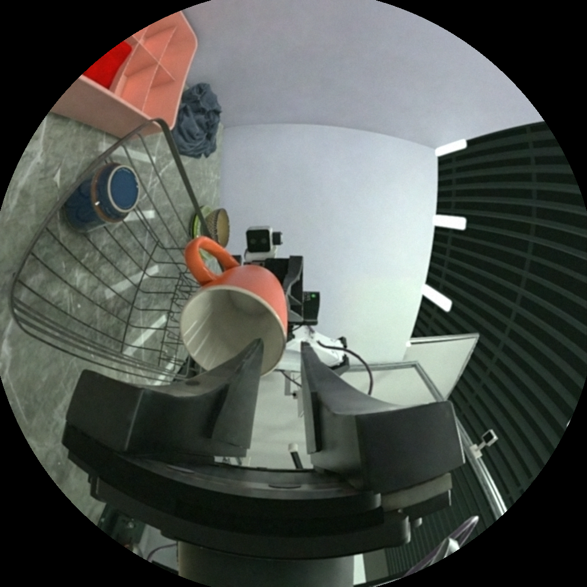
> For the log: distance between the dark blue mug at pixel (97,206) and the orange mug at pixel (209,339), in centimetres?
16.9
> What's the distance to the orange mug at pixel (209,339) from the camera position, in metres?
0.179
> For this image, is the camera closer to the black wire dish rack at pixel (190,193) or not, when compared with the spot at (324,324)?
yes
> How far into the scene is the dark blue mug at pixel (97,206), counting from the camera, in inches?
4.7
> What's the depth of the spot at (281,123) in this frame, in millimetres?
593
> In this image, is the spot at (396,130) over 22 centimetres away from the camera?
yes
